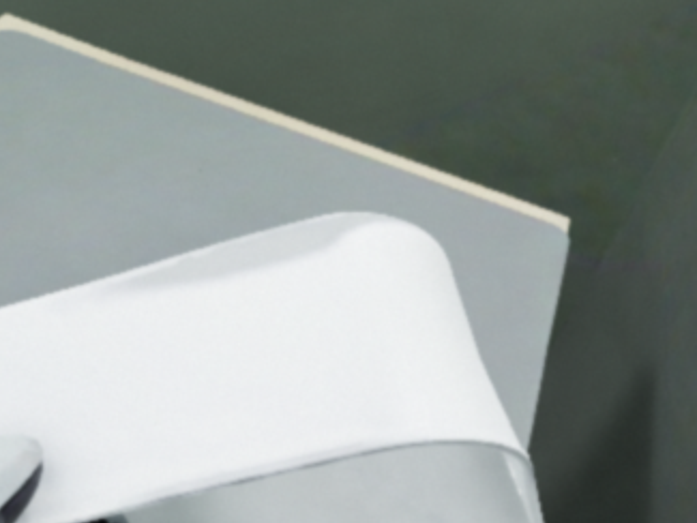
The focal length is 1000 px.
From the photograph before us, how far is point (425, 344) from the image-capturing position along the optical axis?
11.89 inches

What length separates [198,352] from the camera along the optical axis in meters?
0.31

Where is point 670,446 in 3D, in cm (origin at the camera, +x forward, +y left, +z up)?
(95.8, -31.8, -18.3)

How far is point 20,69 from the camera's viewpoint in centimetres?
97.7

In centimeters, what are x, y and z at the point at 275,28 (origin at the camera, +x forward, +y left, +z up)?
(135.0, 9.2, 29.7)

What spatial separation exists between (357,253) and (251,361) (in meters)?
0.05

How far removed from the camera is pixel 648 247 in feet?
4.11

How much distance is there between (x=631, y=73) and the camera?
4.223 ft

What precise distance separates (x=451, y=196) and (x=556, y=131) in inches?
16.77

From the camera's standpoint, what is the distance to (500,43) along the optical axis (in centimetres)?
129.9

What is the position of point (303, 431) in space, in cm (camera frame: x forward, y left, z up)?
(28.4, 1.3, -4.9)

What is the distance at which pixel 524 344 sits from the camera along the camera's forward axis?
856 mm

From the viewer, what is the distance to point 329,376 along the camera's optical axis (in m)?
0.29

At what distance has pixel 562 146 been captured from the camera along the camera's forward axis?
1371 mm
